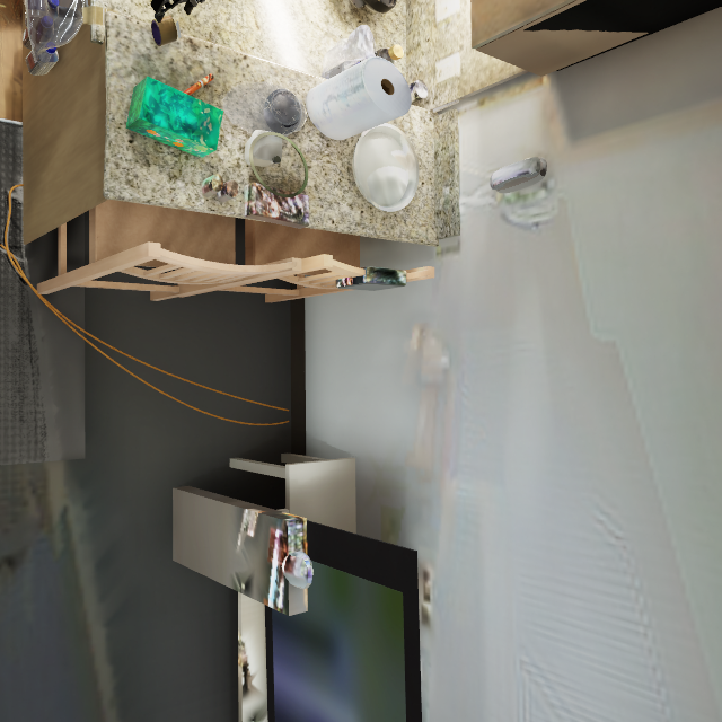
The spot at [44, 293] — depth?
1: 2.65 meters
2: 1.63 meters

1: 2.65 meters

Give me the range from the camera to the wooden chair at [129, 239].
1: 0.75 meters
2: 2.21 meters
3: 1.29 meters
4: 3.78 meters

2: 2.21 meters

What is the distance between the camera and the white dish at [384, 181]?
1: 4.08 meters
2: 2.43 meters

2: 2.43 meters

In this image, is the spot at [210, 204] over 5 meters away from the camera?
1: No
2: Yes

1: No

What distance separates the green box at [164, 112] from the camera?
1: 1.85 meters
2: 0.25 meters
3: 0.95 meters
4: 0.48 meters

1: 1.85 meters

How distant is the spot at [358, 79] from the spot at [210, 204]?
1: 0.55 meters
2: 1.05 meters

1: 0.55 meters

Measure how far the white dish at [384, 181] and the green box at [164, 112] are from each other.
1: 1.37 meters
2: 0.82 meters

2: 0.82 meters

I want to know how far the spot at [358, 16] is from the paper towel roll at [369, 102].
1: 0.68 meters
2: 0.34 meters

1: 0.68 meters

